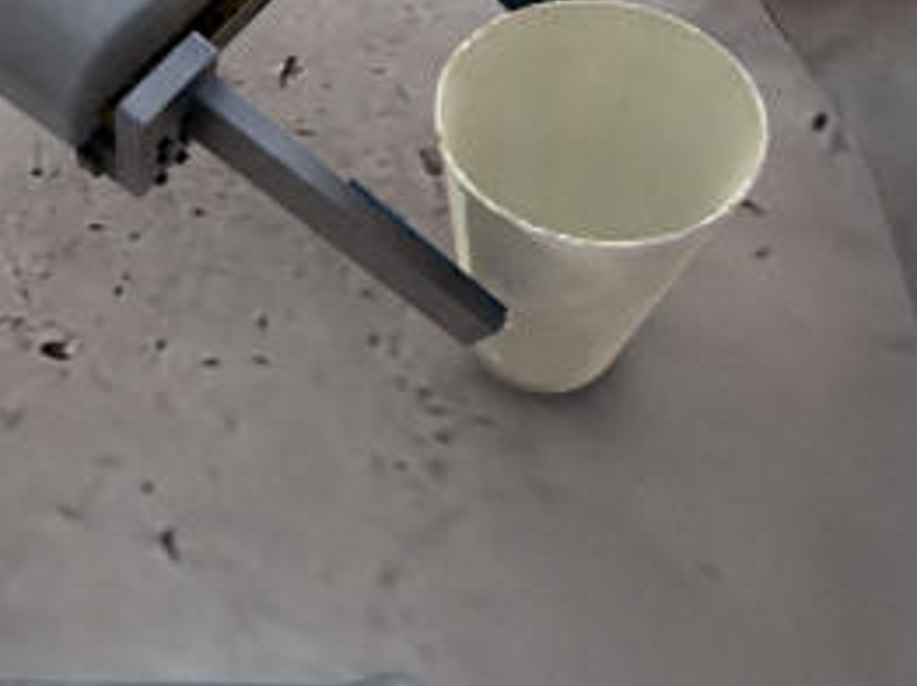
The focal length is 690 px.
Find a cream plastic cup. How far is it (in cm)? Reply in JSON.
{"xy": [628, 197], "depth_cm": 23.8}
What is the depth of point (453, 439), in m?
0.255
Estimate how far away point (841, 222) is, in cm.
29.7
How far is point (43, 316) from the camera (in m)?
0.276
